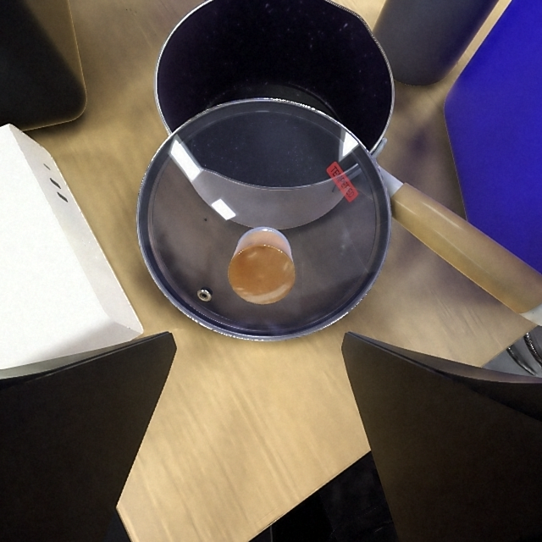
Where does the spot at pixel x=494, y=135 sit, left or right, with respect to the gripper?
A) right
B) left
A
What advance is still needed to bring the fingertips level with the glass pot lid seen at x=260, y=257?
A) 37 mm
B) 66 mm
A
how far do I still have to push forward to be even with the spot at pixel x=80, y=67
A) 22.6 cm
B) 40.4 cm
A
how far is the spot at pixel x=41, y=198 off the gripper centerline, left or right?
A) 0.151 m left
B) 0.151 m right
A
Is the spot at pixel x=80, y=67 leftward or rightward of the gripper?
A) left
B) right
A
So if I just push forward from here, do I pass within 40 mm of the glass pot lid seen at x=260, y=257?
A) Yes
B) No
A
